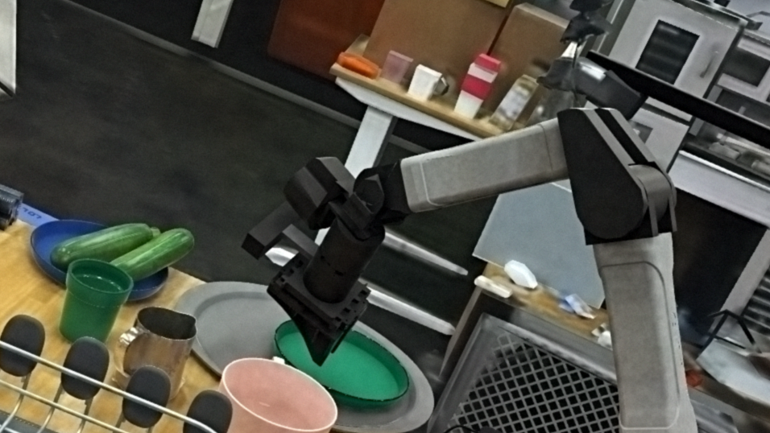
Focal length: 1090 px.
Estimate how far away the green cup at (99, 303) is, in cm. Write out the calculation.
Real size ≈ 6.5 cm
Opposite edges: (64, 297), (121, 307)
Apparent size = √((121 − 64)² + (307 − 297)²) = 58 px
Distance = focal length × real size ÷ apparent size = 1090 × 6.5 ÷ 58 = 122.2 cm
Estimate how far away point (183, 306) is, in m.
1.393
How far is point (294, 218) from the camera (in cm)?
125.0
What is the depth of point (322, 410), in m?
1.162
